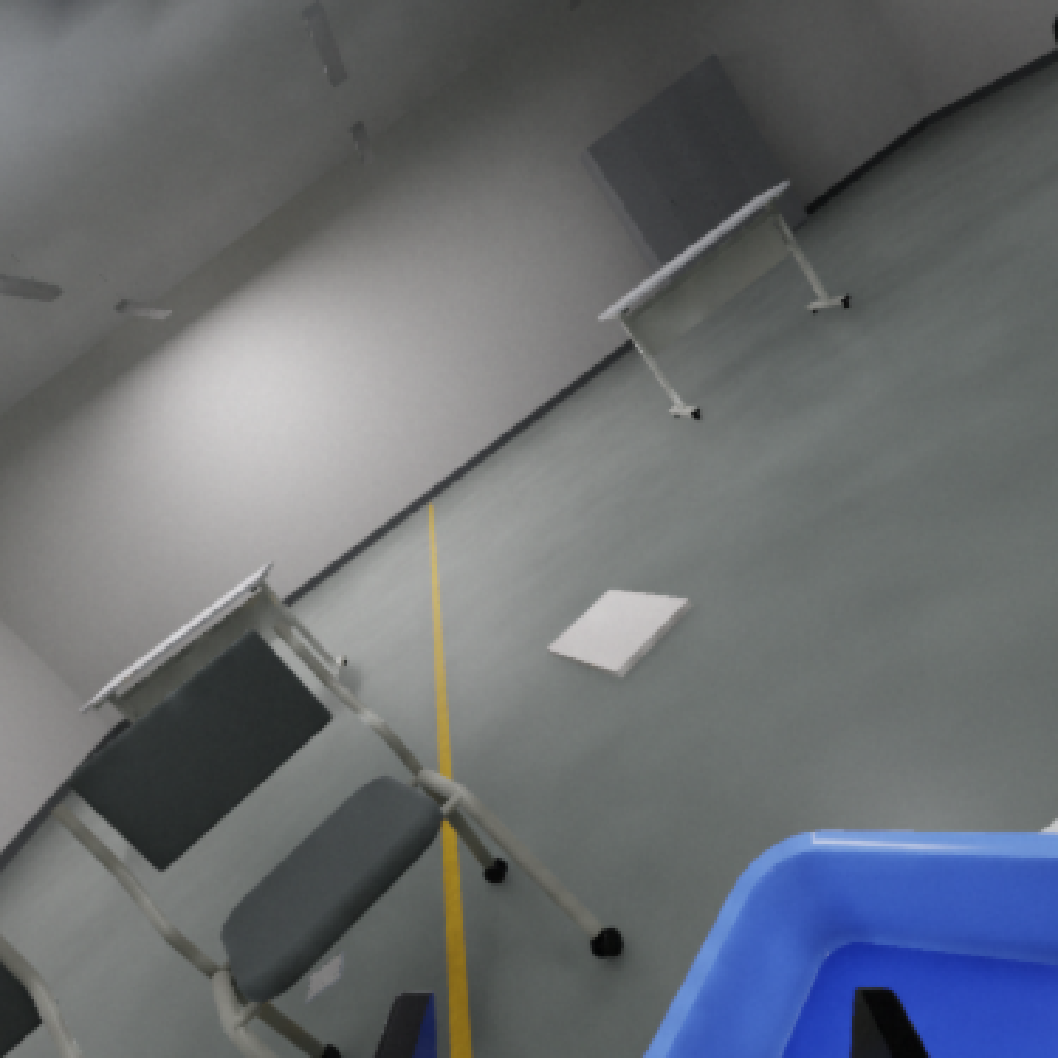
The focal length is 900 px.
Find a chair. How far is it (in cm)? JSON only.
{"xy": [373, 856], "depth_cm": 161.8}
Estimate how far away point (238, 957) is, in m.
1.618
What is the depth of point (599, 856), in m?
2.063
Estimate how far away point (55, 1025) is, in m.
1.469
